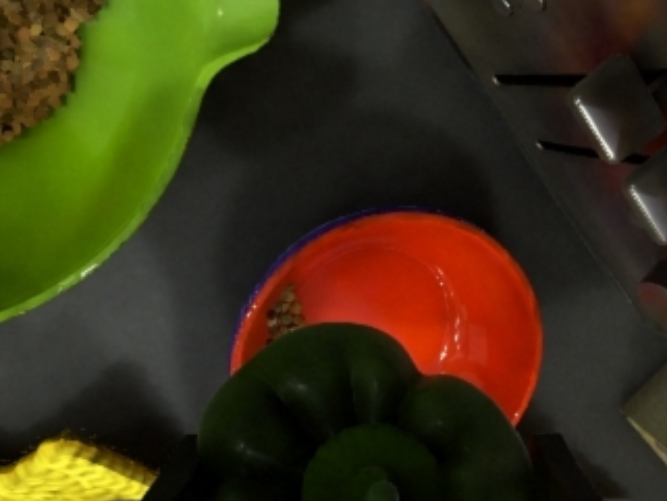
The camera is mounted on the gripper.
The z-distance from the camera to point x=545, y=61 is twenty-three centimetres.
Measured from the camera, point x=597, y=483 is forty-two centimetres away.
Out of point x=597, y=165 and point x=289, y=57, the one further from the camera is point x=289, y=57.
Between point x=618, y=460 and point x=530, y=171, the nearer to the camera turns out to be point x=530, y=171.
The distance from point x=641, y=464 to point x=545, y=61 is thirty centimetres.
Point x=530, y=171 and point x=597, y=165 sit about nine centimetres from each other.
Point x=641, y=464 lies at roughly forty-two centimetres from the camera.
